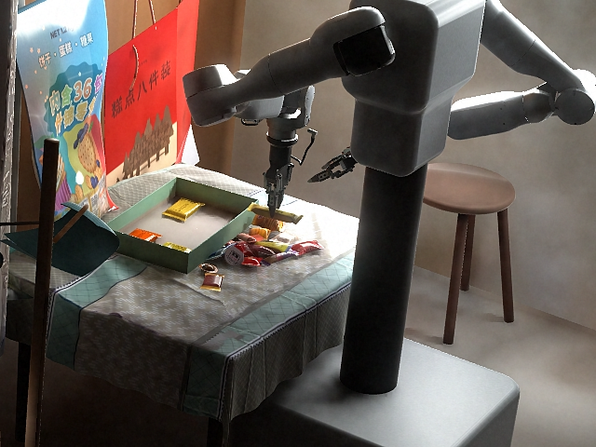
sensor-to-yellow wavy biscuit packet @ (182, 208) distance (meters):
4.32
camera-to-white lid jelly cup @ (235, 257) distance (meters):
4.11
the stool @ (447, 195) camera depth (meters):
4.77
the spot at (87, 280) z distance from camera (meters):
3.98
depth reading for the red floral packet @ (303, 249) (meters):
4.19
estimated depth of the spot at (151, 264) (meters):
4.06
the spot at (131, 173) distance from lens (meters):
4.48
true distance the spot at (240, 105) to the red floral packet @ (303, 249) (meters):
0.52
